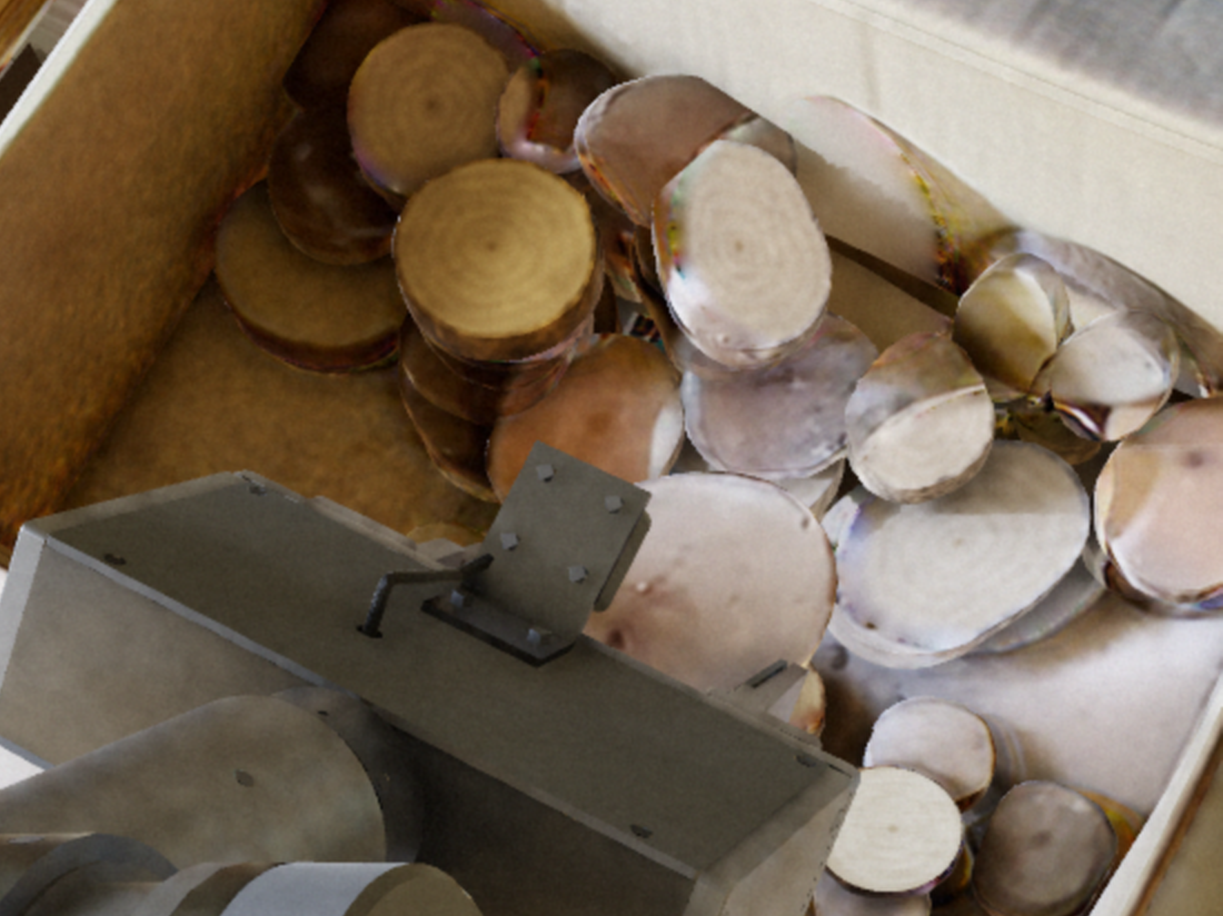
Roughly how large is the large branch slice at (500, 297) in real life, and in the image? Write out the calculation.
Actual size ≈ 7.8 cm
Edges: (467, 162), (528, 408)
Size in the image = sqrt((528 - 467)^2 + (408 - 162)^2) = 253 px
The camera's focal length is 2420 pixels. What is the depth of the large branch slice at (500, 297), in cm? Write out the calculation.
Distance = focal length * actual size / size in the image = 2420 * 7.8 / 253 = 74.6 cm
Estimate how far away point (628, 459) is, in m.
0.740
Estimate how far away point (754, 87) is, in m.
0.738
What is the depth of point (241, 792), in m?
0.378
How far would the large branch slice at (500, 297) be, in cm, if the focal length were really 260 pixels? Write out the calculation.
Distance = focal length * actual size / size in the image = 260 * 7.8 / 253 = 8.0 cm
